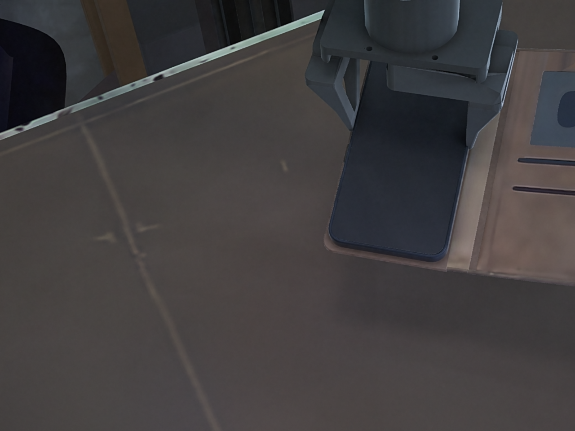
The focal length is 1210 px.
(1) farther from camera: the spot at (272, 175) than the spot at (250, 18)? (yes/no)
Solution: no
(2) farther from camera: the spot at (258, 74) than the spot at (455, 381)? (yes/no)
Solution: yes
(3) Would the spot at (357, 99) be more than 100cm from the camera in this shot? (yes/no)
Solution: no
